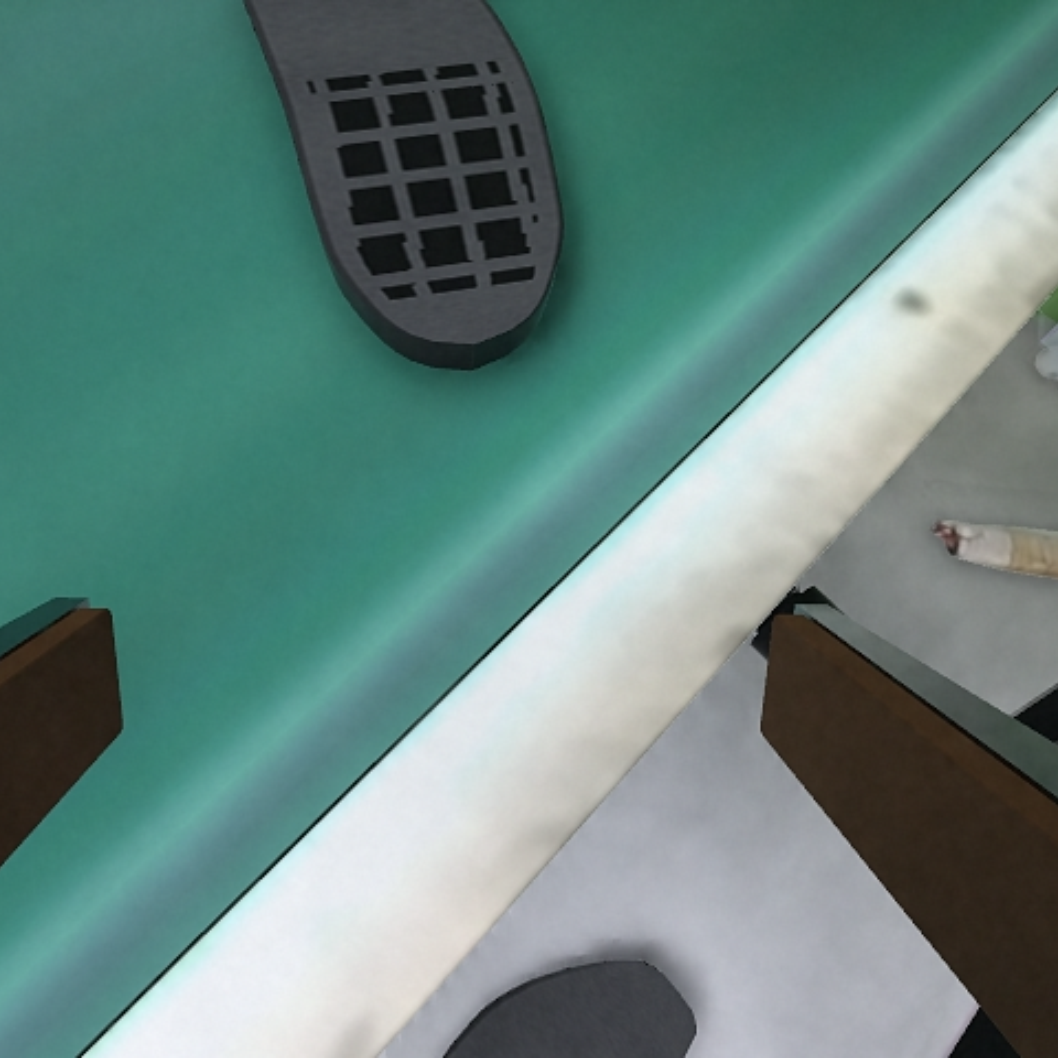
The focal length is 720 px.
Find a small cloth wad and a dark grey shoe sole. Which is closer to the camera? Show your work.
Small cloth wad: at (1056, 364), depth ≈ 53.6 cm
Dark grey shoe sole: at (477, 181), depth ≈ 16.7 cm
Compare the depths: 16.7 < 53.6
Closer: dark grey shoe sole
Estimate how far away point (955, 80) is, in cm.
20.5
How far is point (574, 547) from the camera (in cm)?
15.3
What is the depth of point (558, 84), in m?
0.196
